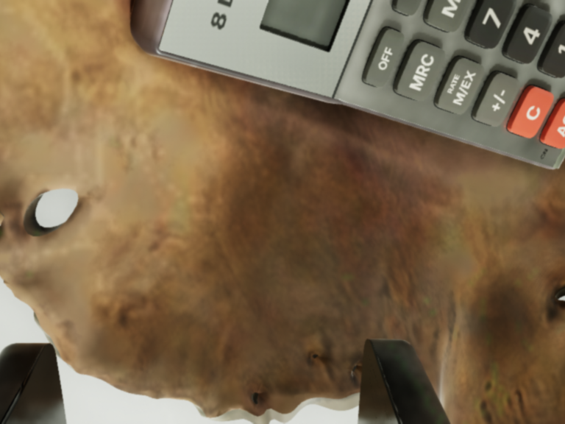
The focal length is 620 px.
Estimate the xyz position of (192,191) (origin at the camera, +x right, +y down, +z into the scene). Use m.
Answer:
(-0.021, -0.005, 0.143)

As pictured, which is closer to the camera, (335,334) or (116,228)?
(116,228)

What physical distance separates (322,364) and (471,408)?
0.064m

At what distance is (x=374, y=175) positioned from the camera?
18.0cm

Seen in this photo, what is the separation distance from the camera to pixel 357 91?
15.6cm

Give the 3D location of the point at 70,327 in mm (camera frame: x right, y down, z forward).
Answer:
(-41, 22, 118)

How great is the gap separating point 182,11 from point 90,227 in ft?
0.152

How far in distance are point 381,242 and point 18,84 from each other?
0.357 ft

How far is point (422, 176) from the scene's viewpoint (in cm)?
19.0

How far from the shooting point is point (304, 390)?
0.491 ft

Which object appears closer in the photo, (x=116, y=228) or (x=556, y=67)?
(x=116, y=228)

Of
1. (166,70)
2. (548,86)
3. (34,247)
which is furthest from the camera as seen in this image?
(548,86)

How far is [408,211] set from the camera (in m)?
0.187

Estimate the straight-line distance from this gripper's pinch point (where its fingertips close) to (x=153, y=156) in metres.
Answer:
0.056

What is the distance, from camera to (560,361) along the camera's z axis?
0.213m

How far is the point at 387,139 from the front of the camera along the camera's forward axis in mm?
185

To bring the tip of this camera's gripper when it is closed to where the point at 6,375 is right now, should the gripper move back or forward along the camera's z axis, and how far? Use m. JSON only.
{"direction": "back", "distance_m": 0.017}

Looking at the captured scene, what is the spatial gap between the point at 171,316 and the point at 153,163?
0.034 meters

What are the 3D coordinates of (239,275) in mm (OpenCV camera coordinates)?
(-11, 16, 152)

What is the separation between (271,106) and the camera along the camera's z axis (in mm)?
160

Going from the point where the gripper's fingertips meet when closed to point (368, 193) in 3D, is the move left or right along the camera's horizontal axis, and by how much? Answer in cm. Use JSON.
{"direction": "right", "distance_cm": 3.5}

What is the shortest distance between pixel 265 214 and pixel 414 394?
8.5 centimetres

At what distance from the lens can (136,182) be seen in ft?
0.430

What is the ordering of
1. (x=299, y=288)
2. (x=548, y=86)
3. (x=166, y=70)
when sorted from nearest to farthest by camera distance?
(x=166, y=70), (x=299, y=288), (x=548, y=86)

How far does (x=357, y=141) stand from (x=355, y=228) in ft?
0.080

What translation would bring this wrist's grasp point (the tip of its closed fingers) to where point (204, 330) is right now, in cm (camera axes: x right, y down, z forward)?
(-0.7, 0.0, 4.5)

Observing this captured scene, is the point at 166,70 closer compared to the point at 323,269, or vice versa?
the point at 166,70
